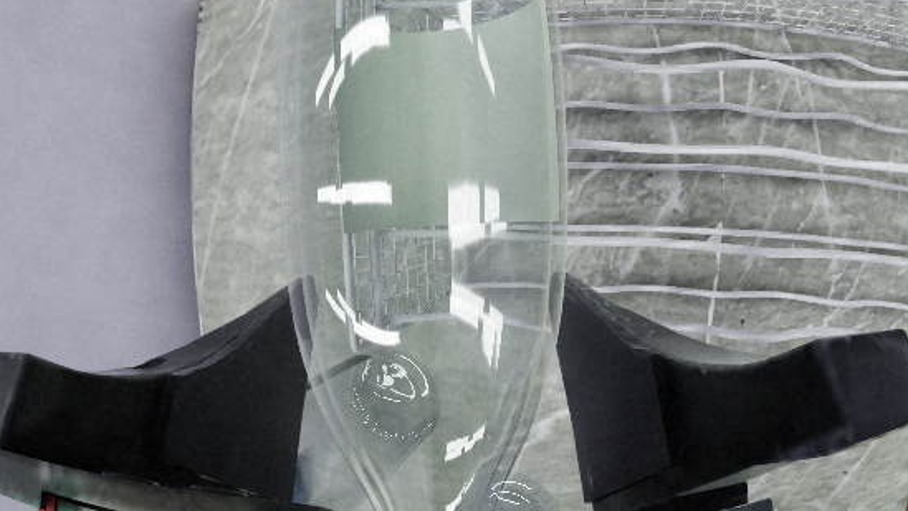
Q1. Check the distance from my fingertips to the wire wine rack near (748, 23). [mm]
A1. 285

